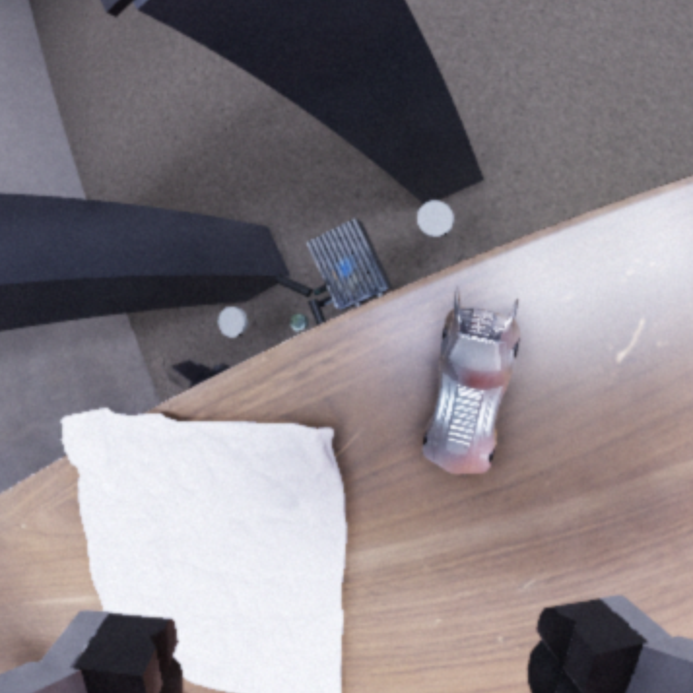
farther target (the white tissue @ <218, 565>, pixel <296, 152>)	Pixel <296, 152>
d(the white tissue @ <218, 565>, pixel <296, 152>)	106.8 cm
pixel <593, 263> ↔ pixel <167, 686> distance	19.4 cm
pixel <416, 127> distance from viewpoint	61.3 cm
pixel <167, 686> camera distance	5.5 cm
farther one between pixel <462, 668> and pixel <278, 43>	Pixel <278, 43>
pixel <655, 226> camera range	16.9 cm
pixel <593, 263> depth estimate	18.0 cm
